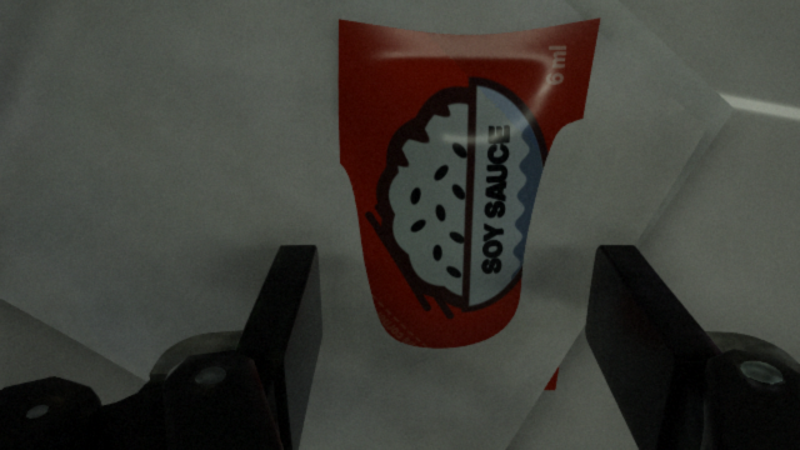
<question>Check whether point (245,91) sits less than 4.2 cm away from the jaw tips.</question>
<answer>nope</answer>
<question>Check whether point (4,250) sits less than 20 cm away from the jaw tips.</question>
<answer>yep</answer>
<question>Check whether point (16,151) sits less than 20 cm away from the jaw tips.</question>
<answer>yep</answer>
